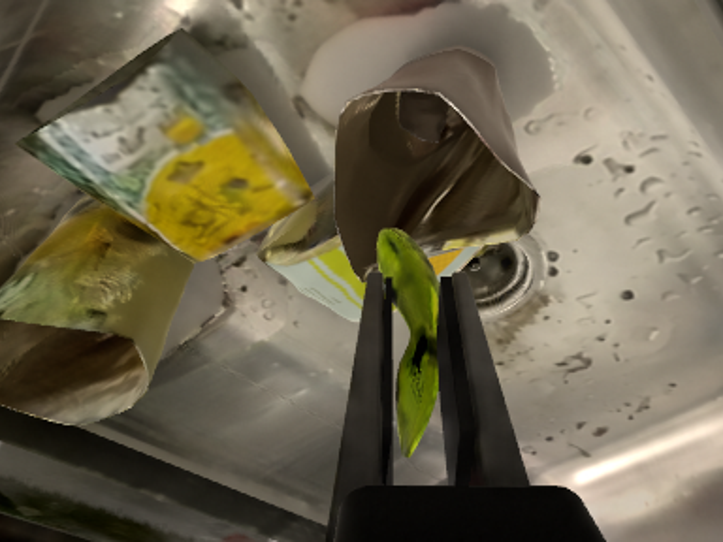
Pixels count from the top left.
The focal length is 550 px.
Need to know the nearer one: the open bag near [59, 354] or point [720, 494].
the open bag near [59, 354]
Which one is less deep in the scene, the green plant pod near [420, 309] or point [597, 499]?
the green plant pod near [420, 309]
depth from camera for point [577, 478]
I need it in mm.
503 millimeters
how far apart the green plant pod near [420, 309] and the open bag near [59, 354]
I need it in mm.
219 millimeters
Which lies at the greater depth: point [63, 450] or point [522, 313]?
point [522, 313]
